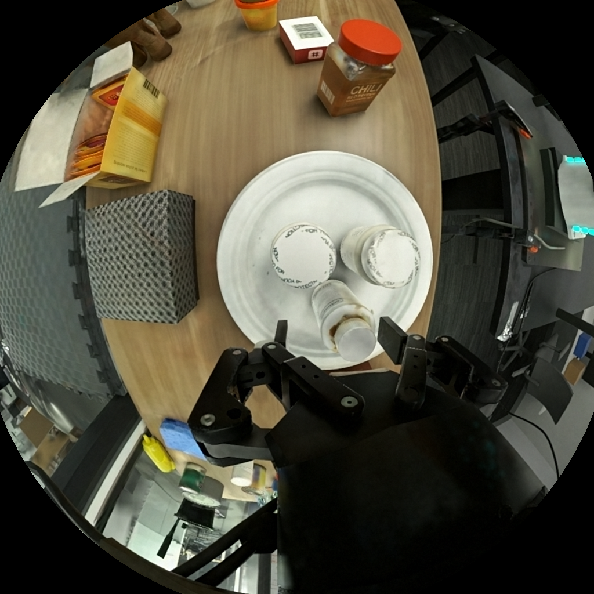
### Find the depth of the surface at (470, 252). Answer in inches.
50 inches

### What's the as-the-crow-flies distance from the yellow bottle at pixel (160, 460) to the surface at (141, 369)? Answer in inches.
9 inches

### Give the depth of the small white red box at pixel (300, 51) relative to the camera. Answer in inches.
5 inches

### Hey, which is nearer the camera, the open yellow box at pixel (125, 155) or the yellow bottle at pixel (160, 460)?
the open yellow box

